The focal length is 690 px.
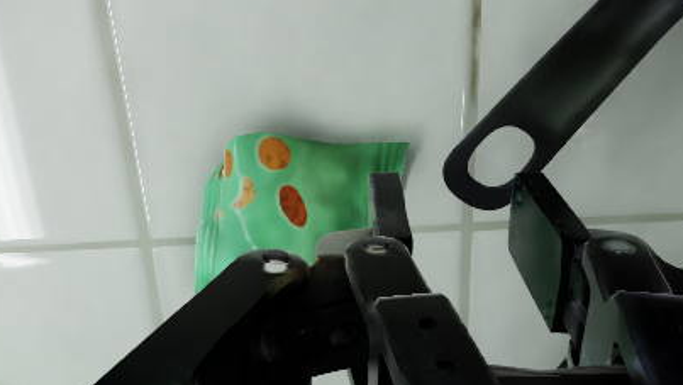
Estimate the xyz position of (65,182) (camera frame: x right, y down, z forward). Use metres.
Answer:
(-0.091, -0.003, 0.226)

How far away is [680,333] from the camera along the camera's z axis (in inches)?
3.80

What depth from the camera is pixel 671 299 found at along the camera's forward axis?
0.341ft

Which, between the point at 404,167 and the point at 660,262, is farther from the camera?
the point at 404,167

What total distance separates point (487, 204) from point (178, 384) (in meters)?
0.119

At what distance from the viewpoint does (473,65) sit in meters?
0.213

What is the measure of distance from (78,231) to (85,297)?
0.027m

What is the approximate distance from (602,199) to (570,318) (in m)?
0.107

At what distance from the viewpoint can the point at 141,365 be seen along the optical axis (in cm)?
9.6

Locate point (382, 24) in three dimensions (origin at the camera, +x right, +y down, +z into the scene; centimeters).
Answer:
(1.2, -5.1, 20.7)

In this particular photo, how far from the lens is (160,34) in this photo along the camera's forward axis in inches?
8.13

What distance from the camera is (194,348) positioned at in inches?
3.92

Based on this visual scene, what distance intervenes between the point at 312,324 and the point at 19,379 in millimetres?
188

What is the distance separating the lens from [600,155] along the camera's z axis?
0.226m

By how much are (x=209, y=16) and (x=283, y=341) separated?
11.8 cm

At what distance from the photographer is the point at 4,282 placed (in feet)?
0.794

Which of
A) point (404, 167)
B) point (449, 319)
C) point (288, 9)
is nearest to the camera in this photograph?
point (449, 319)

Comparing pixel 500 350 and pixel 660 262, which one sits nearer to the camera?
pixel 660 262

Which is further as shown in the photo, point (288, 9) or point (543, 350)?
point (543, 350)

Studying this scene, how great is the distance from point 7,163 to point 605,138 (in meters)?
0.195

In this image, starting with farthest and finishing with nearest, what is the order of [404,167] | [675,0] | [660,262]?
[404,167] > [675,0] > [660,262]

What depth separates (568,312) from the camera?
0.453 feet

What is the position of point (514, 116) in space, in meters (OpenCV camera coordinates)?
(0.044, -0.020, 0.177)
